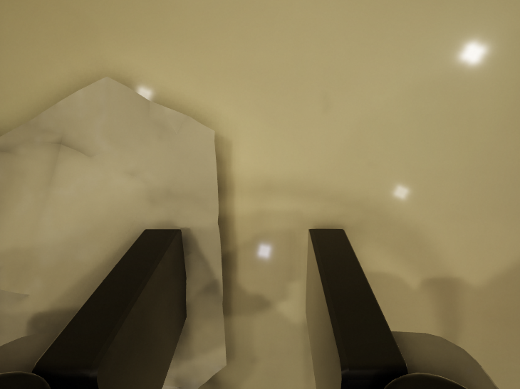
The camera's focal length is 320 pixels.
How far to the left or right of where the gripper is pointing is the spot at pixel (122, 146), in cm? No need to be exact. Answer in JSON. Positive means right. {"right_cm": -3}
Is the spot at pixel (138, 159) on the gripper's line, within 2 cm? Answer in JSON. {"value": false}
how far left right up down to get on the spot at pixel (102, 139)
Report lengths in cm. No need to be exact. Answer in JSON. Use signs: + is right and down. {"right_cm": -3, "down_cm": -3}
